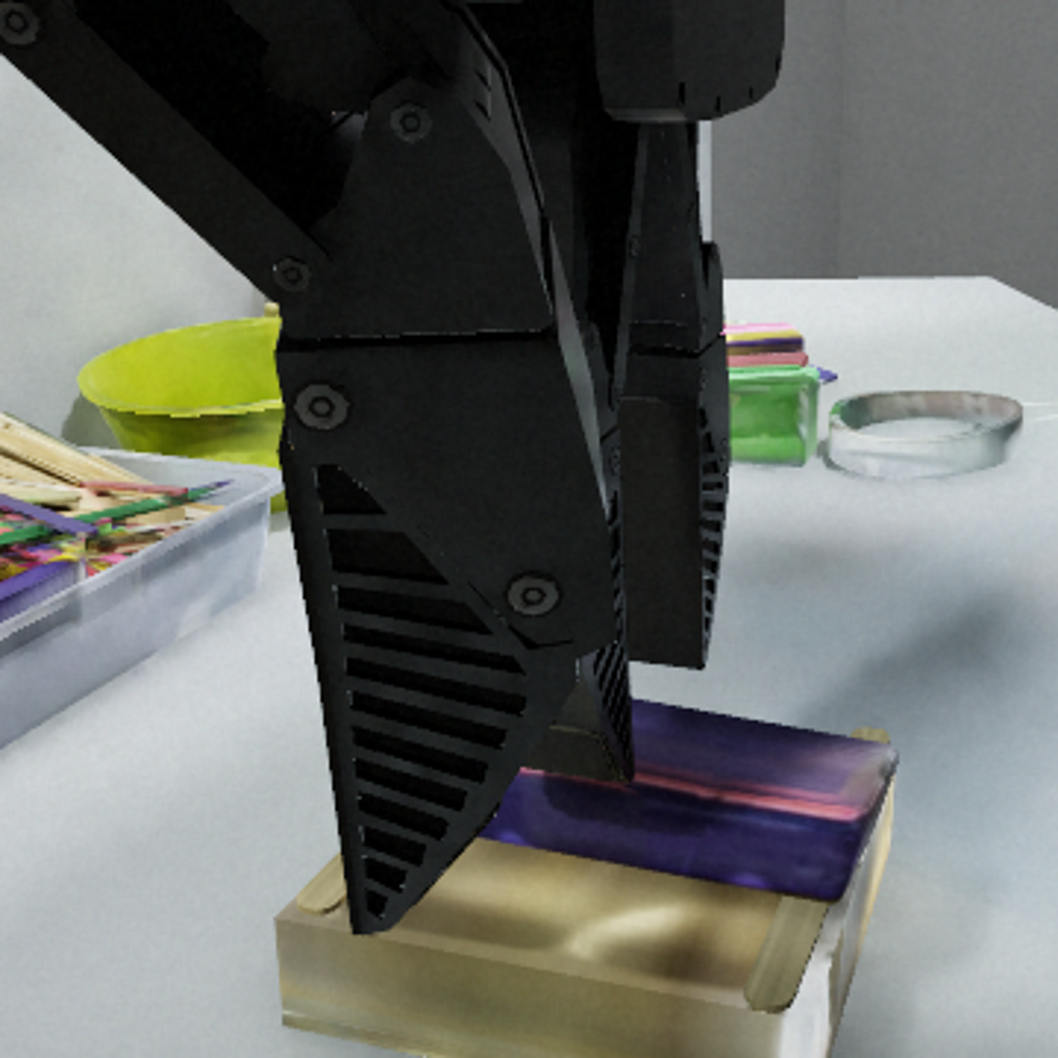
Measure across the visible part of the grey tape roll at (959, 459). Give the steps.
True span ≈ 8.3 cm
Edge pixels: (829, 434), (1022, 434)
Apparent span = 1022 − 829 = 193 px
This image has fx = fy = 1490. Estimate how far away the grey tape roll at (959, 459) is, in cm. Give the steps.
Depth = focal length × true span ÷ apparent span = 1490 × 8.3 ÷ 193 = 64.1 cm
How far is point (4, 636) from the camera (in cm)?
42.7
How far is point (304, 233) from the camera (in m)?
0.118
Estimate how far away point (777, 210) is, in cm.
211.4
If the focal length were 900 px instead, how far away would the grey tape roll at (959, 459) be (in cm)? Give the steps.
Depth = focal length × true span ÷ apparent span = 900 × 8.3 ÷ 193 = 38.7 cm
